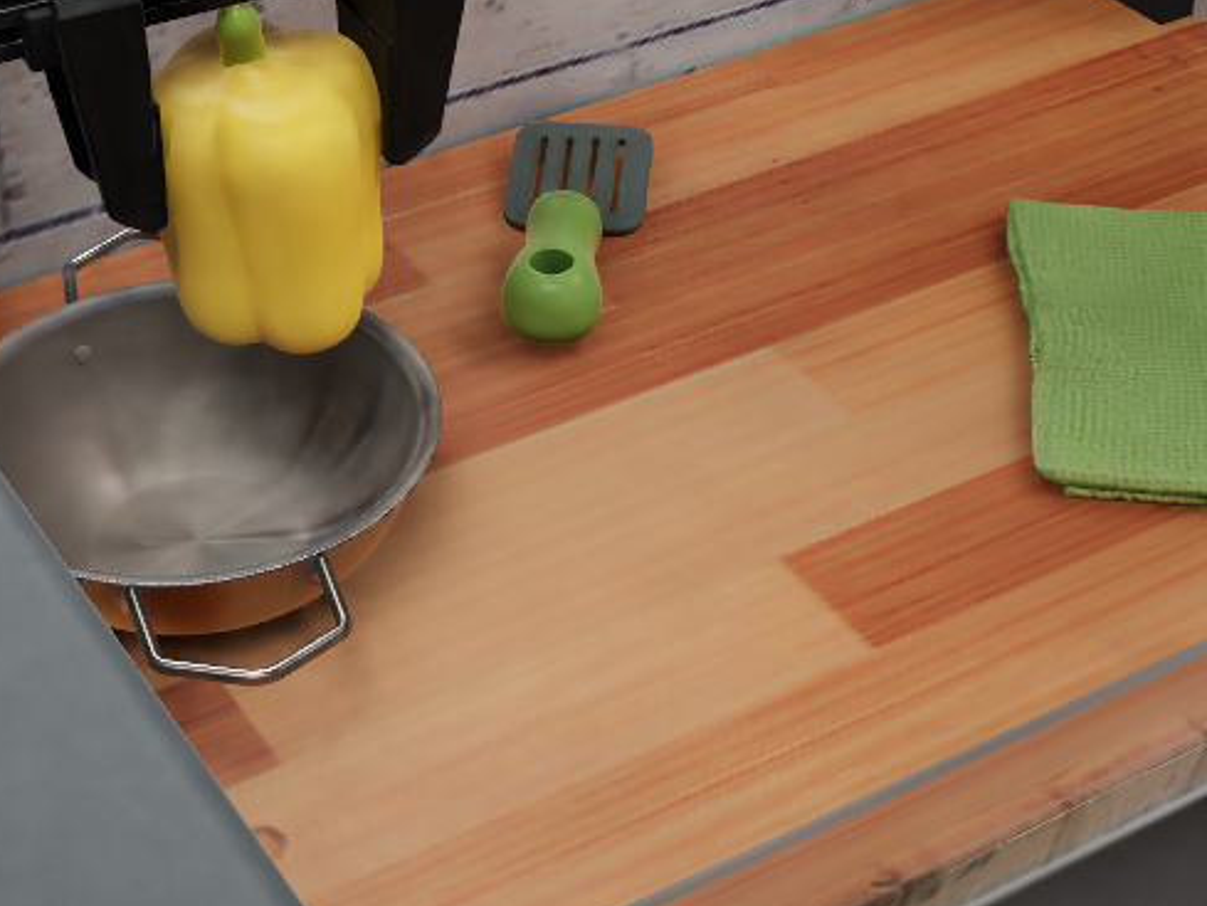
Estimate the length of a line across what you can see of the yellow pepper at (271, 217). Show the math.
Real size ≈ 6.2 cm
Edges: (262, 22), (278, 347)
Size in the image = √((278 - 262)² + (347 - 22)²) = 325 px
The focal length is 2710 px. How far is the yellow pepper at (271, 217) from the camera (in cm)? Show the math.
Depth = focal length × real size / size in the image = 2710 × 6.2 / 325 = 51.7 cm
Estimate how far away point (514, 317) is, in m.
0.59
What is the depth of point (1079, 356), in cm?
57.9
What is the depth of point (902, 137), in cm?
67.0
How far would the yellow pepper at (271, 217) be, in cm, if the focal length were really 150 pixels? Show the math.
Depth = focal length × real size / size in the image = 150 × 6.2 / 325 = 2.9 cm
